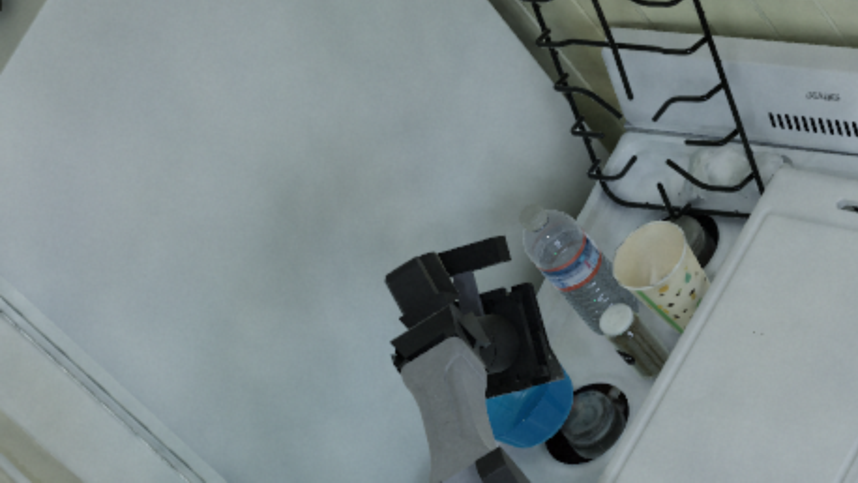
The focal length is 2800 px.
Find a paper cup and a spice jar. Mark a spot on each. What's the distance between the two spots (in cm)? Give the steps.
Paper cup: at (665, 259), depth: about 300.2 cm
Spice jar: at (636, 354), depth: about 295.4 cm
Difference in the image plane: about 10.6 cm
Depth difference = 300.2 - 295.4 = 4.8 cm
Straight-line distance = sqrt(difference in the image plane^2 + depth difference^2) = sqrt(10.6^2 + 4.8^2) = 11.6 cm
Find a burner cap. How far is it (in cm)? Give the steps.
Pixel: (585, 414)
Edge pixels: (578, 443), (600, 393)
Apparent size = sqrt((600 - 578)^2 + (443 - 393)^2) = 55 px
Real size: about 6.0 cm
Depth = focal length * real size / apparent size = 2800 * 6.0 / 55 = 305.5 cm
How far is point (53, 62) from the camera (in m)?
2.626
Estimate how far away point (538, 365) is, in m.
2.718
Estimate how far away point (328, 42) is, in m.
2.904
